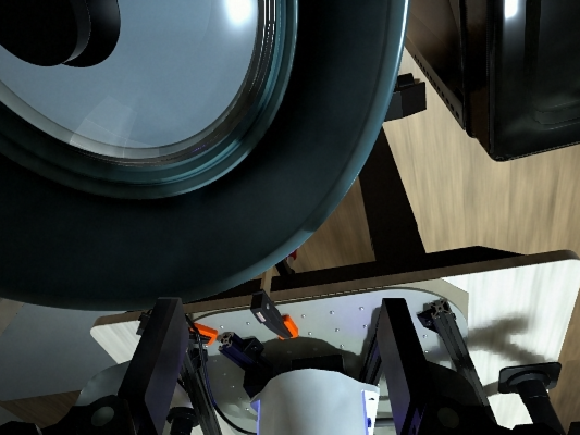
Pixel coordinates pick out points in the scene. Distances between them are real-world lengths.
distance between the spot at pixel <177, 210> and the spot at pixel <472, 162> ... 1222 millimetres.
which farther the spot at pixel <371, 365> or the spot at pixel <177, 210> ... The spot at pixel <371, 365>.
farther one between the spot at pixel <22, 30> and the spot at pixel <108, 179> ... The spot at pixel <108, 179>.
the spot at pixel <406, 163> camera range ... 1270 millimetres.
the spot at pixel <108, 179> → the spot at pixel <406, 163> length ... 1144 millimetres.
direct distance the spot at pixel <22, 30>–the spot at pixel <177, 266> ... 133 millimetres.
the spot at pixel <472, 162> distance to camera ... 1256 millimetres.
